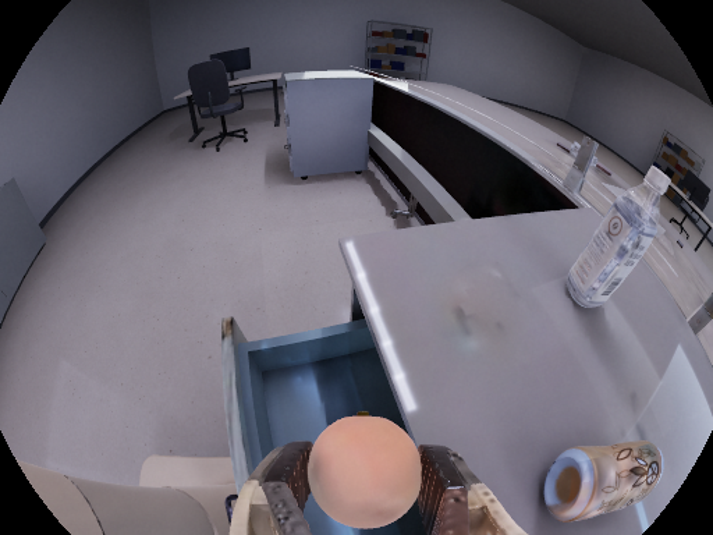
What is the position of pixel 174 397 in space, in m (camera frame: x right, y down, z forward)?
(-0.805, 0.577, 0.908)

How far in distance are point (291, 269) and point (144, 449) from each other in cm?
121.2

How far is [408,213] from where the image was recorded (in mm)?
1789

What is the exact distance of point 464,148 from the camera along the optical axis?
1.155 meters

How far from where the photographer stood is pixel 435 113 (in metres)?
1.298

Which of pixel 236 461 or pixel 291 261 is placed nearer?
pixel 236 461

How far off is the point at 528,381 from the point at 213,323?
1.331m

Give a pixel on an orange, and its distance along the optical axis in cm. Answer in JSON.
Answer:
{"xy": [351, 453], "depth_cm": 8.9}

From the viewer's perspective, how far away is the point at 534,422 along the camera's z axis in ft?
0.576

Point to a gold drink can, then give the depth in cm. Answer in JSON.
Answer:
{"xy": [574, 479], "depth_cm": 10.7}

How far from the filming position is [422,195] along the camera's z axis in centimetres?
136.3

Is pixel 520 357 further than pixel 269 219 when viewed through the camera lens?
No

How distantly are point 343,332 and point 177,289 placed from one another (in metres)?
1.380

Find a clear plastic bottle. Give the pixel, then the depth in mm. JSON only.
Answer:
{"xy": [606, 264], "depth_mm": 215}

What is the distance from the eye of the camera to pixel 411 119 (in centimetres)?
155.9

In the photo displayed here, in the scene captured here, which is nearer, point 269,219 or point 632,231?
point 632,231

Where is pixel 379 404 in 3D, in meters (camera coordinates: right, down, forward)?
(0.036, 0.217, 0.389)

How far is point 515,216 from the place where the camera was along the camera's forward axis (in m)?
0.394

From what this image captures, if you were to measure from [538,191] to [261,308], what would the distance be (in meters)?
1.325

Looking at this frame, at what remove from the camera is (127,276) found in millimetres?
1356
